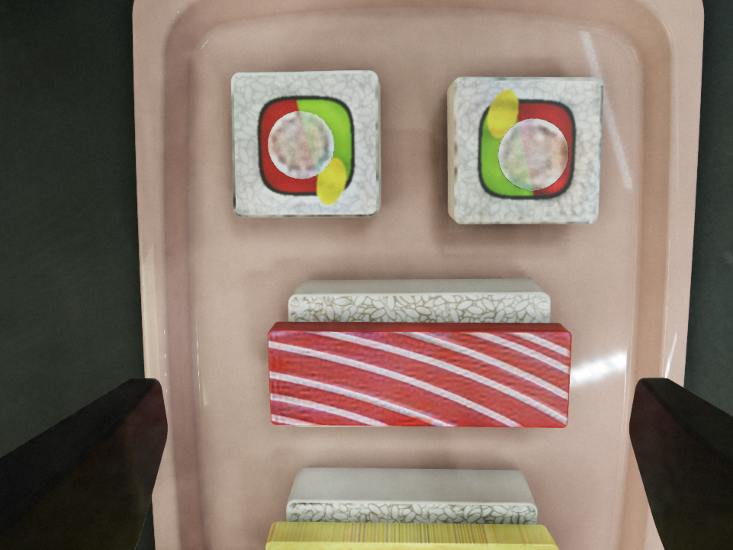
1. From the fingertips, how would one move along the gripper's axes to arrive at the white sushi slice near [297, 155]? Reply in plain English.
The three-part move needed to put the fingertips on the white sushi slice near [297, 155] is 0.025 m left, 0.016 m up and 0.084 m forward.
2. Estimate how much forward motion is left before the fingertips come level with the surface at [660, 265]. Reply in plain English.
Projected onto the approach axis, the distance from the fingertips to the surface at [660, 265] comes to 0.089 m.
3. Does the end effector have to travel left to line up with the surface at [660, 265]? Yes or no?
no
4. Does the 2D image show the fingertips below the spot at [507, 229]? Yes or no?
Yes.
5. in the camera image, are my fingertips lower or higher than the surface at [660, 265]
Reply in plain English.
In the camera image, the fingertips appear lower than the surface at [660, 265].
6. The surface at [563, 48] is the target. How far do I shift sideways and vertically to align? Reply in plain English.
To face the surface at [563, 48] head-on, the hand should translate 0.047 m right and 0.039 m up.
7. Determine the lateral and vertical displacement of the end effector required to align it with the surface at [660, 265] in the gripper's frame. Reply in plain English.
To line the gripper up with the surface at [660, 265] in its own frame, it should move 0.074 m right and 0.017 m down.
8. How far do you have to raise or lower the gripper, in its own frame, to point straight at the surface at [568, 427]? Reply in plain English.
Aligning the fingers with the surface at [568, 427], as seen in the wrist camera, takes a vertical move of 0.068 m down.
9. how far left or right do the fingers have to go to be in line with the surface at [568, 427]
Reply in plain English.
The side-to-side move that centers the gripper on the surface at [568, 427] is 0.052 m right.
